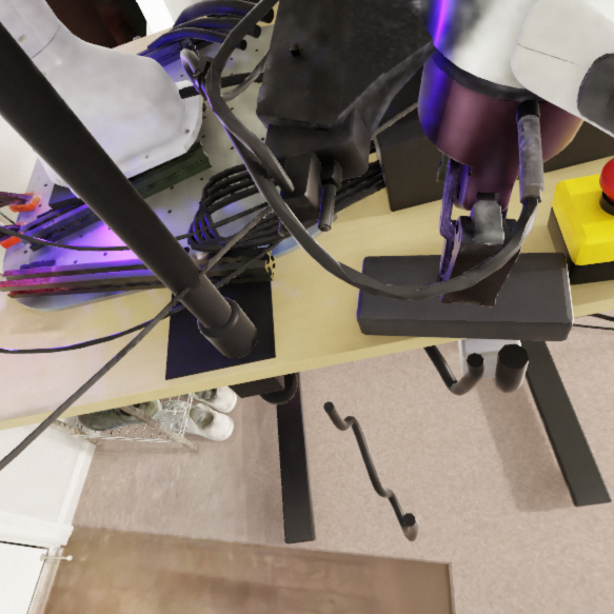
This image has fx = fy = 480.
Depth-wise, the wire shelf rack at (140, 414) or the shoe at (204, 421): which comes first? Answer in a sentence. The wire shelf rack is closer to the camera.
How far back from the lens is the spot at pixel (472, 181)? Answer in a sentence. The spot at pixel (472, 181) sits about 0.227m away.
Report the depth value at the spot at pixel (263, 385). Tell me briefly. Roughly 0.466m.
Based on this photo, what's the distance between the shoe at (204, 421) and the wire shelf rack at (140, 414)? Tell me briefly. Around 0.354m.
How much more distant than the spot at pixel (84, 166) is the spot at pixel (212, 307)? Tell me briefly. Around 0.130m, I think.
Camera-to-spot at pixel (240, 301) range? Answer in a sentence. It's roughly 0.470m from the lens.
